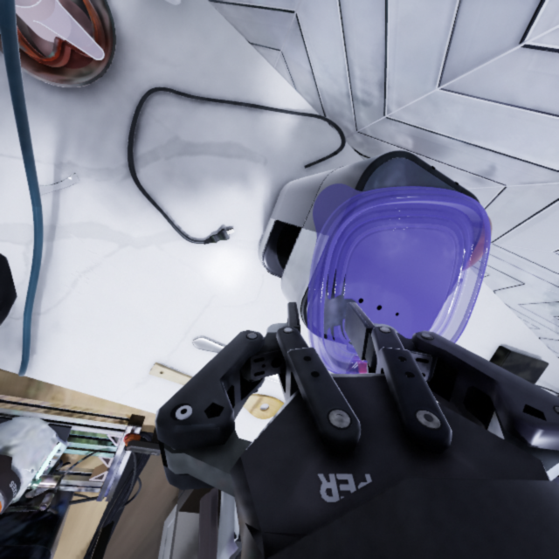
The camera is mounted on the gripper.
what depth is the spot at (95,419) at 62.0 centimeters
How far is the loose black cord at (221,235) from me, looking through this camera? 38.5 centimeters
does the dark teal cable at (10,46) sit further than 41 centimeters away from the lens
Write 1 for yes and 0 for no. 0
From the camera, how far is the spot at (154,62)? 31.6 centimeters
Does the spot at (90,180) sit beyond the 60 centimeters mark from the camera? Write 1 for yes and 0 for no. 0
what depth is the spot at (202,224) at 39.1 centimeters
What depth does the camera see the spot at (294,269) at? 23.6 centimeters
